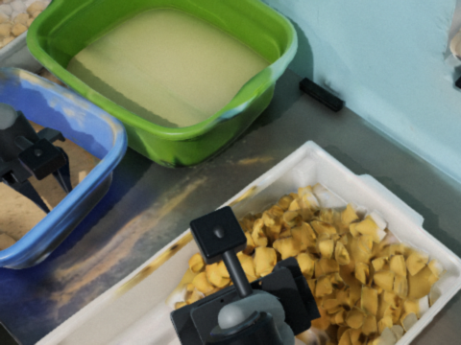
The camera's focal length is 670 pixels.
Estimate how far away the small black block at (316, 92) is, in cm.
119.3
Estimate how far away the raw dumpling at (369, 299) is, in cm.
81.9
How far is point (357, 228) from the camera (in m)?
0.902
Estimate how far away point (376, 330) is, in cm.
82.1
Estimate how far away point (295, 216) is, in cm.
91.7
